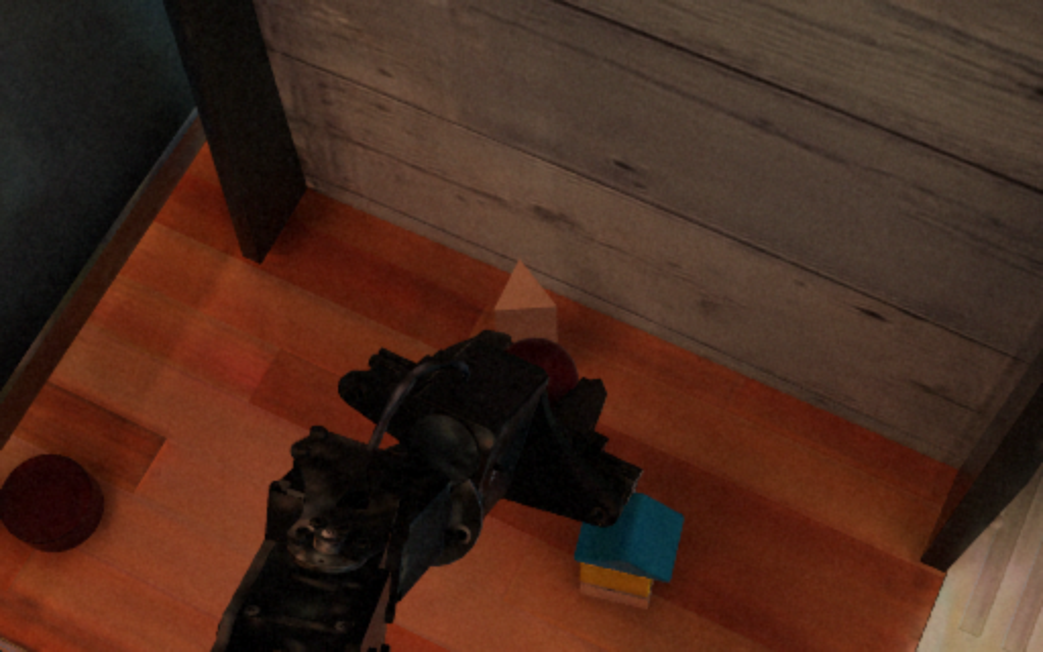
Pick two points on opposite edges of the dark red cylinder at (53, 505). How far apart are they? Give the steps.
Real span ≈ 4.3 cm
Edge pixels: (16, 468), (87, 539)
Span in the image = √((87 - 16)² + (539 - 468)²) = 100 px
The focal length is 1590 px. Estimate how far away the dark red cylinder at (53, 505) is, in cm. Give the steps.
Depth = focal length · real span / span in the image = 1590 · 4.3 / 100 = 68.4 cm
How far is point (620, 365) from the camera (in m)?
0.718
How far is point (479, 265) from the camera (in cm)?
74.0
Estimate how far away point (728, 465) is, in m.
0.697
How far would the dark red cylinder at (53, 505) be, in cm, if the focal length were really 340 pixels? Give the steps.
Depth = focal length · real span / span in the image = 340 · 4.3 / 100 = 14.6 cm
